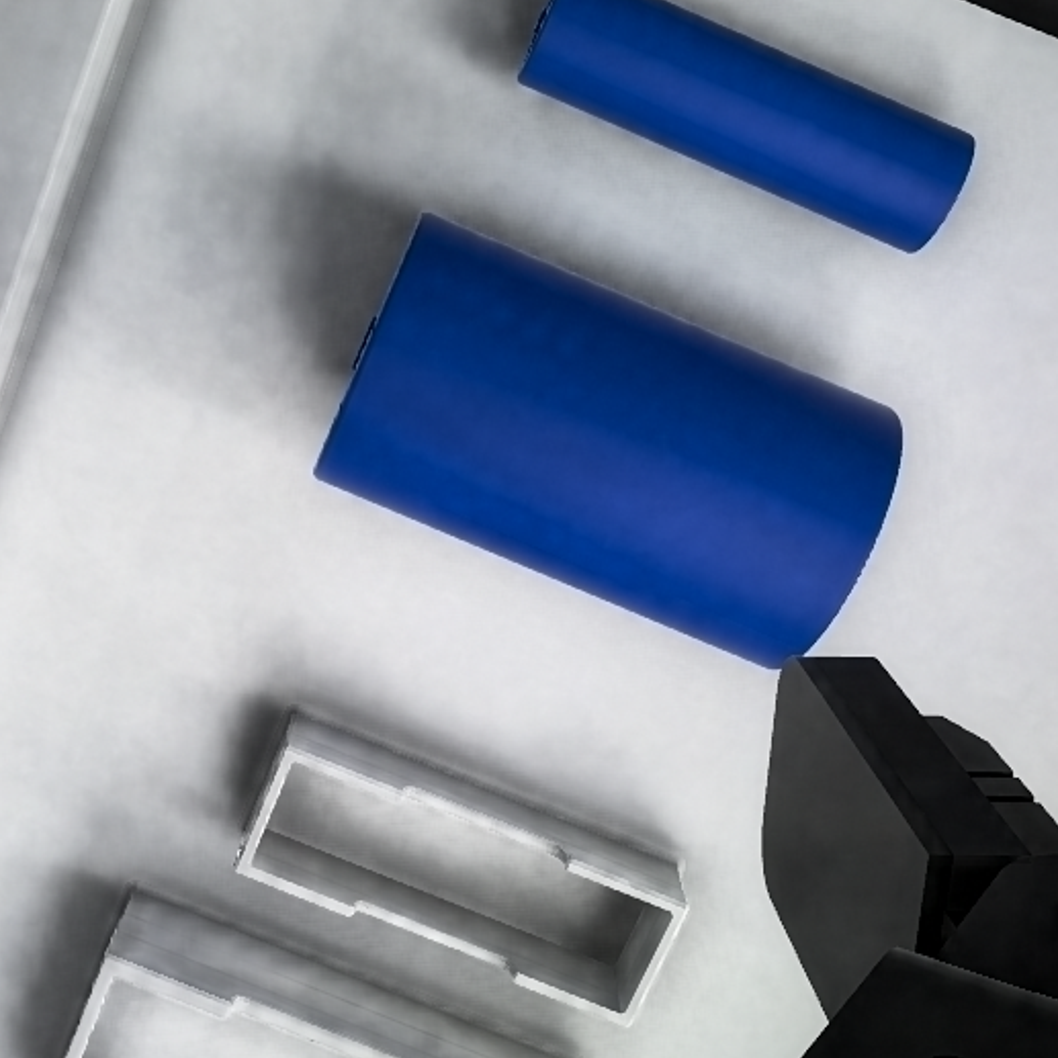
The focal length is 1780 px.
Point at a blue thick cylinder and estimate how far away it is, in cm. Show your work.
Location: (490, 375)
Opposite edges: (363, 341), (869, 555)
Size in the image = √((869 − 363)² + (555 − 341)²) = 549 px
True size ≈ 5.8 cm
Distance from the camera = focal length × true size / size in the image = 1780 × 5.8 / 549 = 18.8 cm
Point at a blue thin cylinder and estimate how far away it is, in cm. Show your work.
Location: (621, 66)
Opposite edges: (538, 18), (955, 200)
Size in the image = √((955 − 538)² + (200 − 18)²) = 455 px
True size ≈ 5.0 cm
Distance from the camera = focal length × true size / size in the image = 1780 × 5.0 / 455 = 19.6 cm
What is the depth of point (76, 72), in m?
0.201
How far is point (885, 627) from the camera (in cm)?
22.3
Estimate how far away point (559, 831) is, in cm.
22.8
